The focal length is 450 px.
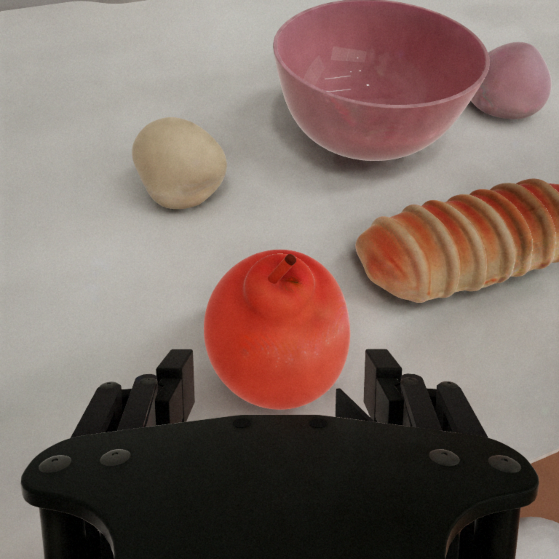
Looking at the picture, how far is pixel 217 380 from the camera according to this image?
9.61 inches

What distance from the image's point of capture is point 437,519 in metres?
0.066

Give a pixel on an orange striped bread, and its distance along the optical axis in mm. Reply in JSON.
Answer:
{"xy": [399, 262], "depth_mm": 250}

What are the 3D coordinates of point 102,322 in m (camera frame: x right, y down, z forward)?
(-0.104, 0.026, 0.265)

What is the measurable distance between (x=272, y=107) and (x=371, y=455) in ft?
1.195

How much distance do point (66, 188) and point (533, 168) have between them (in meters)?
0.357

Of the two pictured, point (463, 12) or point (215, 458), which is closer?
point (215, 458)

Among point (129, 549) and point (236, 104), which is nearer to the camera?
point (129, 549)

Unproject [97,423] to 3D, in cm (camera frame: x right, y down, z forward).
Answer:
(-4.1, 3.2, 10.1)

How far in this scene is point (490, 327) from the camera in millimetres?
265

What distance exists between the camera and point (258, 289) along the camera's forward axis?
0.600ft

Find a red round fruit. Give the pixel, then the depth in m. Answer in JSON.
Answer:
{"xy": [247, 330], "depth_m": 0.187}

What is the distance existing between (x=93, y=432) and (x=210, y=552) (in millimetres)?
49

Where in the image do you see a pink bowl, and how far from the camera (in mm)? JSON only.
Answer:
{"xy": [406, 92], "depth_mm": 378}

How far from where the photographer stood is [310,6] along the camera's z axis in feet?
1.690

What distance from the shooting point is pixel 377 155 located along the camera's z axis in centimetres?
31.3

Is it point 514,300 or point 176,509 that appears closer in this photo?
point 176,509

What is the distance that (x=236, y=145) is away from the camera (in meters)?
0.364

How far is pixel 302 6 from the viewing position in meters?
0.515

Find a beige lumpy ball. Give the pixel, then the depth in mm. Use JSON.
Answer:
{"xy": [177, 159], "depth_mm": 287}

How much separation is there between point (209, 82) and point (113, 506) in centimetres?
41.4
